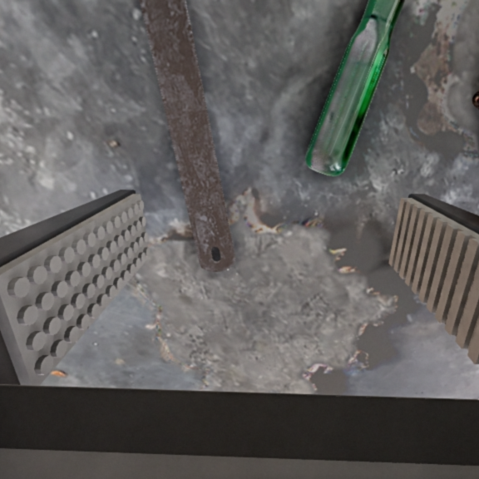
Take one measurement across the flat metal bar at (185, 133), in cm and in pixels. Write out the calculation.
True size ≈ 2.5 cm
Edges: (171, 137), (210, 128)
Size in pixels = √((210 - 171)² + (137 - 128)²) = 40 px
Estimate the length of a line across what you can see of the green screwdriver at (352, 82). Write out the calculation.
True size ≈ 2.2 cm
Edges: (336, 76), (374, 91)
Size in pixels = √((374 - 336)² + (91 - 76)²) = 41 px
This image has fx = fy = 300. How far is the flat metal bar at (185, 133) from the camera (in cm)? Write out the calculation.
Distance = focal length · true size / size in pixels = 300 · 2.5 / 40 = 18.8 cm
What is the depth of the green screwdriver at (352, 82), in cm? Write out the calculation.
Distance = focal length · true size / size in pixels = 300 · 2.2 / 41 = 16.1 cm
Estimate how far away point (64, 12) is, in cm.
16.5
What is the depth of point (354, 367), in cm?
23.7
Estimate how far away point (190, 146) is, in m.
0.18
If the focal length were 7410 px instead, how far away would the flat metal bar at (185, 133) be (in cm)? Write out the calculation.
Distance = focal length · true size / size in pixels = 7410 · 2.5 / 40 = 463.1 cm
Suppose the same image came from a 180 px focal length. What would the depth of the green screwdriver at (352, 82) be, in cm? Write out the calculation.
Distance = focal length · true size / size in pixels = 180 · 2.2 / 41 = 9.7 cm
